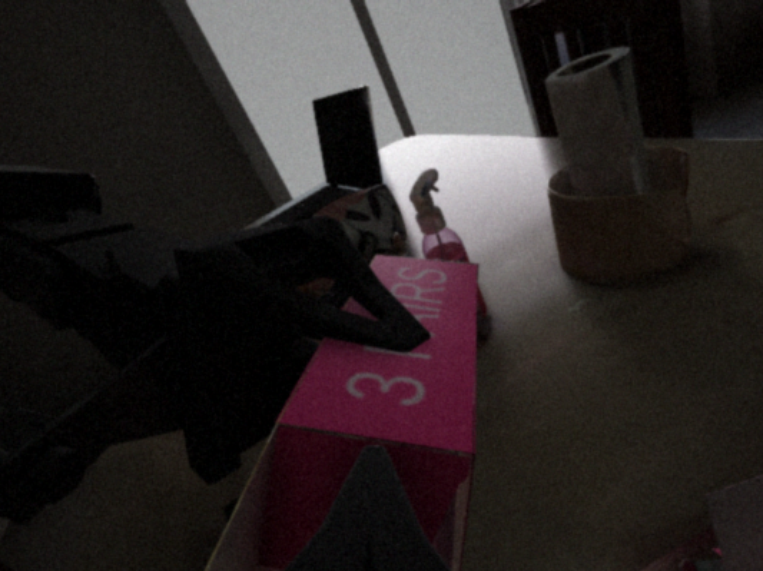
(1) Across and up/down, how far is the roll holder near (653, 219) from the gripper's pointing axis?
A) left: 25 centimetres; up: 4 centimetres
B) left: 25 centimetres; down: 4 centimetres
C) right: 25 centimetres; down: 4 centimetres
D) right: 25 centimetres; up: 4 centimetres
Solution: C)
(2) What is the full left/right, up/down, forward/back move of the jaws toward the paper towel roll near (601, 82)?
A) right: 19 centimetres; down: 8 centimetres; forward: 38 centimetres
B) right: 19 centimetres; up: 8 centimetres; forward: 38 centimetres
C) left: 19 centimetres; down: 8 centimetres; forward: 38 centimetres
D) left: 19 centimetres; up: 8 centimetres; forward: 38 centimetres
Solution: B)
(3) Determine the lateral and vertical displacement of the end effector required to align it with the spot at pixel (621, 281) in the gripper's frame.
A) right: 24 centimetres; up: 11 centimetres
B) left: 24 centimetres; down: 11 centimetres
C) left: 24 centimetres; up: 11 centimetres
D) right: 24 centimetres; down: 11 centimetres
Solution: D)
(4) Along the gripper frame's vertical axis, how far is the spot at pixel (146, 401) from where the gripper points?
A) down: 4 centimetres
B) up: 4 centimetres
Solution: A)
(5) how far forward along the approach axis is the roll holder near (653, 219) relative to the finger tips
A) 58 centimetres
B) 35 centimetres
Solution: B)
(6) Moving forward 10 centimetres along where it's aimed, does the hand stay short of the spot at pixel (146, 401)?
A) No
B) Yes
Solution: A)
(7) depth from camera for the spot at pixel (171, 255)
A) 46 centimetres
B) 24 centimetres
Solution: B)
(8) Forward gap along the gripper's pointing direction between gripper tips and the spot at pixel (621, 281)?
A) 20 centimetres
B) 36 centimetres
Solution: B)
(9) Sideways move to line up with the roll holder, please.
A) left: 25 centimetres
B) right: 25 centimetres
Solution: B)
